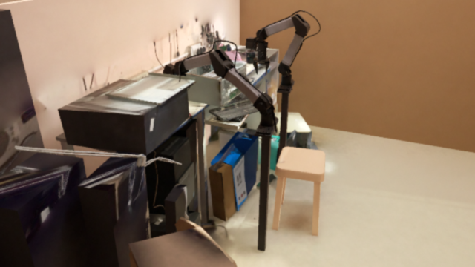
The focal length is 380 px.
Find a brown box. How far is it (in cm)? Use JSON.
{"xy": [217, 173], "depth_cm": 232.0}
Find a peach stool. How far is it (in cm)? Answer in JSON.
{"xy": [290, 157], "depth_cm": 230.3}
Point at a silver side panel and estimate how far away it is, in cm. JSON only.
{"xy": [151, 90], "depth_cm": 179.8}
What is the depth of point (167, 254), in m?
1.426
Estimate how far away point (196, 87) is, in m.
2.130
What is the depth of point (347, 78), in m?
3.415
